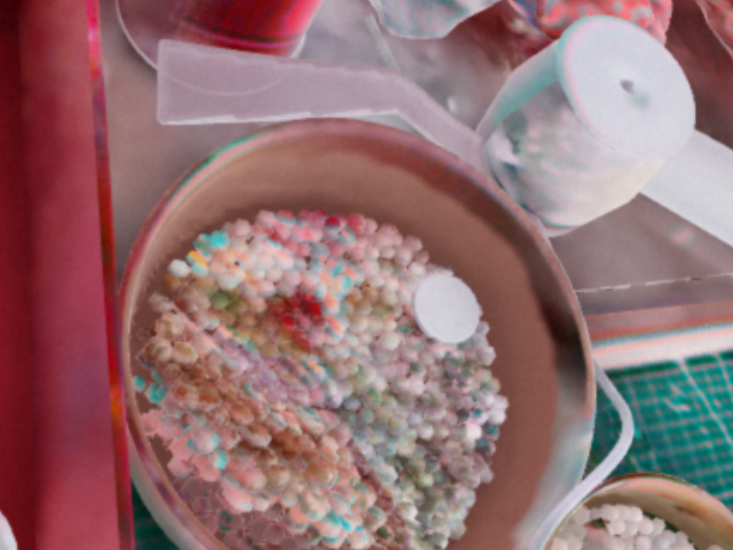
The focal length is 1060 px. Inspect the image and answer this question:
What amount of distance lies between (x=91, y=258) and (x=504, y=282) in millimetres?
166

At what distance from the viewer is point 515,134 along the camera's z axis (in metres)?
0.377

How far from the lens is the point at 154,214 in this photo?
0.301 meters

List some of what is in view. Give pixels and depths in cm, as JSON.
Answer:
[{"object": "white spool", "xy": [598, 117], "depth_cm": 35.5}, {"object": "pale translucent strip", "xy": [207, 98], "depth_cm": 34.0}]

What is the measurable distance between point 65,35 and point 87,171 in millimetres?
50

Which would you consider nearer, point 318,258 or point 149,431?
point 149,431

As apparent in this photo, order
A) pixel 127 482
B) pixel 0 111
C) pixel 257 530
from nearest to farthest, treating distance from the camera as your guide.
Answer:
pixel 127 482 → pixel 257 530 → pixel 0 111

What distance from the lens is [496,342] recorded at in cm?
37.5

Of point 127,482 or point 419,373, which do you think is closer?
point 127,482

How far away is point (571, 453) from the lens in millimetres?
328

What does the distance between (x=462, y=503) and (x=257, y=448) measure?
0.282 ft

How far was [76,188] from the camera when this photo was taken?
259mm

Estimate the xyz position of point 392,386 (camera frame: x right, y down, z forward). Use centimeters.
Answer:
(0.9, 3.6, 34.9)

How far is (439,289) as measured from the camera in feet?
1.195

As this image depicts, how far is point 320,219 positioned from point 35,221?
90 mm

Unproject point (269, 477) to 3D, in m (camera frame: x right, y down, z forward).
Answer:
(-0.025, 0.052, 0.279)

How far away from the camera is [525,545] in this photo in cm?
30.7

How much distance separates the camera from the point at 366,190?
1.198 ft
